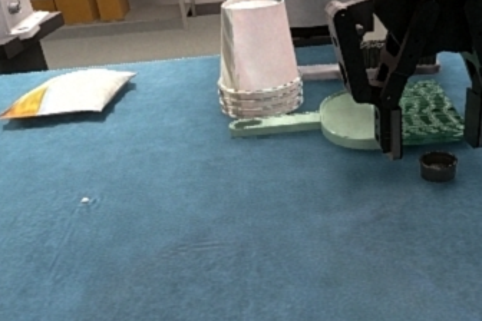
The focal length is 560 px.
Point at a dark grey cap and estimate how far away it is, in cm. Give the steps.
Location: (448, 169)
Edge pixels: (419, 167), (457, 167)
Size in pixels = 457 - 419 = 38 px
Real size ≈ 2.5 cm
Distance from the camera = focal length · real size / size in pixels = 560 · 2.5 / 38 = 36.8 cm
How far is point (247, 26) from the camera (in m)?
0.470
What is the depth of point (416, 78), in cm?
57.1
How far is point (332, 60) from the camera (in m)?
0.644
